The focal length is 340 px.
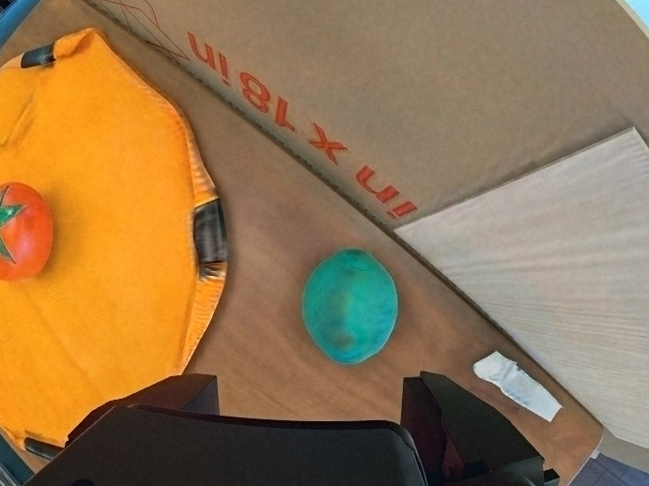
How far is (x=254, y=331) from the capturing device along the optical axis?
0.183 meters

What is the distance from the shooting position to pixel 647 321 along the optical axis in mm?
78

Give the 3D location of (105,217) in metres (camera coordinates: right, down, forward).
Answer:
(-0.133, -0.015, 0.177)

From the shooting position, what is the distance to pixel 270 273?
185 mm

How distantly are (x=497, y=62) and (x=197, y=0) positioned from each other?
0.123 meters

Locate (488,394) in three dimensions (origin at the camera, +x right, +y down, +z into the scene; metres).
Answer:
(0.107, 0.100, 0.190)

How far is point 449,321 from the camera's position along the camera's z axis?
19.0 cm

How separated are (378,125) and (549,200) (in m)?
0.063

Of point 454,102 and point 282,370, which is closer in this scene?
point 454,102

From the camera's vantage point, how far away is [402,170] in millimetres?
130

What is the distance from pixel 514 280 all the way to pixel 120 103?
244mm

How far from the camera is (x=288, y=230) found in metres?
0.187

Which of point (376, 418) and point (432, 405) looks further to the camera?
point (376, 418)

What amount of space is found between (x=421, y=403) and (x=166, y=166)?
17.9 cm

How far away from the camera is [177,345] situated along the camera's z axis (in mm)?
174

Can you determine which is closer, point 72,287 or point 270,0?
point 270,0

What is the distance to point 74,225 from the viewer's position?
0.175 m

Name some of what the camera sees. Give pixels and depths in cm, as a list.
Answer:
- red tomato (3, 245): 12.5 cm
- wood look board (586, 229): 7.6 cm
